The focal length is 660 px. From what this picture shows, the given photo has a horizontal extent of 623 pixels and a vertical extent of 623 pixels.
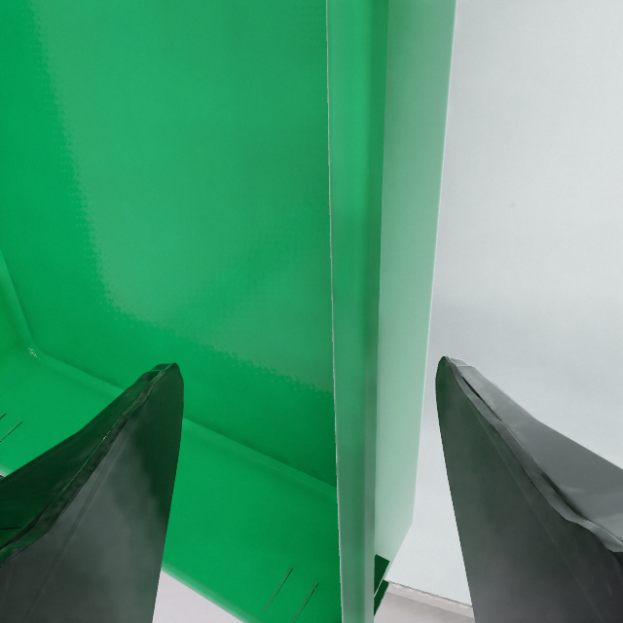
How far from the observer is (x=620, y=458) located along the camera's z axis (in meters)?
0.36

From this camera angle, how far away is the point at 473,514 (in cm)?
11.6

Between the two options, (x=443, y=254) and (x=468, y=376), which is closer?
(x=468, y=376)

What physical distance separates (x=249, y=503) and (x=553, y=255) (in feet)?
0.62

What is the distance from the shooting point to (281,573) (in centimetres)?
25.5

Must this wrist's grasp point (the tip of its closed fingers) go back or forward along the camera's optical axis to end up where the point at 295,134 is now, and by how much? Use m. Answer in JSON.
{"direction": "forward", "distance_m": 0.060}

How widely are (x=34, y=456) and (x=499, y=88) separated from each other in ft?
0.91

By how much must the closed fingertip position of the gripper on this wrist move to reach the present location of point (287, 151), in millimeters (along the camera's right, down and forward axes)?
(-7, -56, 64)

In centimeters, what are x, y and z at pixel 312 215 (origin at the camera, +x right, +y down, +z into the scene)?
(0.0, -3.0, 20.9)

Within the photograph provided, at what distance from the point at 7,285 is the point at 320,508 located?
0.20 meters

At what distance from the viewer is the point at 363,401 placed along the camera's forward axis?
148 mm

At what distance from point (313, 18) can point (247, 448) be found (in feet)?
0.62

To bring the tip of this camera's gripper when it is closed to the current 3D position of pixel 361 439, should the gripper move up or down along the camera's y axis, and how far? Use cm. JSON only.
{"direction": "down", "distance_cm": 2.2}

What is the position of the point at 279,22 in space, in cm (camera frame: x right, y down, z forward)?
(-0.9, -7.8, 18.0)

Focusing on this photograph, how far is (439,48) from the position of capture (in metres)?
0.15

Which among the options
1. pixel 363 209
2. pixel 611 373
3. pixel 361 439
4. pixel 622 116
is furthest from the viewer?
pixel 611 373

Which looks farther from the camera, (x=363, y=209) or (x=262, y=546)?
(x=262, y=546)

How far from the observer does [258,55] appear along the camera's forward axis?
18.9cm

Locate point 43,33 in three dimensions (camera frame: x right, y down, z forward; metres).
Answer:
(-0.093, -0.097, 0.232)

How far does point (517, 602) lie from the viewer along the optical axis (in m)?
0.09

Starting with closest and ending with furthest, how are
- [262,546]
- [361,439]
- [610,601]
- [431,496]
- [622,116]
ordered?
[610,601], [361,439], [262,546], [622,116], [431,496]

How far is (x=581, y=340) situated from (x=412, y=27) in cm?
24.7

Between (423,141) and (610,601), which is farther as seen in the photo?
(423,141)

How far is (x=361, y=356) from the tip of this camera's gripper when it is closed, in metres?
0.01

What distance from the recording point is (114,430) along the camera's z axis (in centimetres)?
10.0

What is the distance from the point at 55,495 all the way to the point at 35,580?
0.01m

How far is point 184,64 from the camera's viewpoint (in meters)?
0.20
